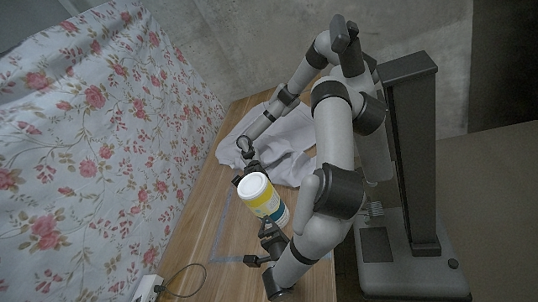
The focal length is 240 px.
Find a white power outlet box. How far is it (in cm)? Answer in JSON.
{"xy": [145, 292], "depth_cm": 85.2}
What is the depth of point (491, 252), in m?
1.24
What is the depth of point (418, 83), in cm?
61.5
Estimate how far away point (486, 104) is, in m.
1.61
